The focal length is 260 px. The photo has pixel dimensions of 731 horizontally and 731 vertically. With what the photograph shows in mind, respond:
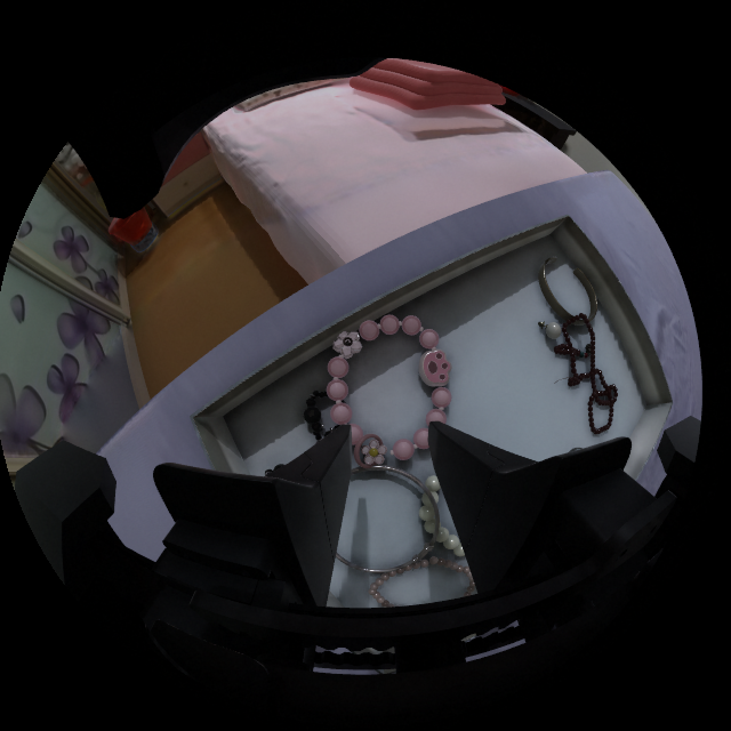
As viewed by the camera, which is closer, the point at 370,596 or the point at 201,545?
the point at 201,545

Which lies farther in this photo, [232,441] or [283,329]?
[283,329]

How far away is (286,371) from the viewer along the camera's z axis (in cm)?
15.5

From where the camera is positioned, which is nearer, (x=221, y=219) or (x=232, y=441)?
(x=232, y=441)

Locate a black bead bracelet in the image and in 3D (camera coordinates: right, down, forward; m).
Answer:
[312,417], at (-0.030, 0.030, 0.143)

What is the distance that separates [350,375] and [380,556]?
0.120 metres

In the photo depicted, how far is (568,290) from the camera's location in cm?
17.5

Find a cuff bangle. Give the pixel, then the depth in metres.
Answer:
[547, 290], 0.166 metres

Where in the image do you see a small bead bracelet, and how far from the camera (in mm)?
(376, 585), 122 mm

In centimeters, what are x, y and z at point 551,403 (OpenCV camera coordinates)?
(13.6, 2.8, 15.3)

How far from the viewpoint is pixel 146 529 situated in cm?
13.1

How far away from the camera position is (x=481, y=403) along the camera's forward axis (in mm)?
154

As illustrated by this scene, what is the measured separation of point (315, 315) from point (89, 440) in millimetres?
983

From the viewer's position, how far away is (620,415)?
14.9cm

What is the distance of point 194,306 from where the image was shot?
101.2 centimetres

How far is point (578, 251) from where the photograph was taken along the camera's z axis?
170 mm

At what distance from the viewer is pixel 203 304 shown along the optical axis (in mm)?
1013

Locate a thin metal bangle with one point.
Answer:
(426,547)

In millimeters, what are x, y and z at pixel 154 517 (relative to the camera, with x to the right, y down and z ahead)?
(-174, 126, 134)

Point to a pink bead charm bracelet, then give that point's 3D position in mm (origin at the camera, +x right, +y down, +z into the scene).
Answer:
[430,372], at (38, 4, 149)

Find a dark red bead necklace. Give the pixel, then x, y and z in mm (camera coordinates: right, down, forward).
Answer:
(567, 350), at (159, -12, 159)

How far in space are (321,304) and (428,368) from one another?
8.5cm

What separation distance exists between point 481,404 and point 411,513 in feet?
0.269
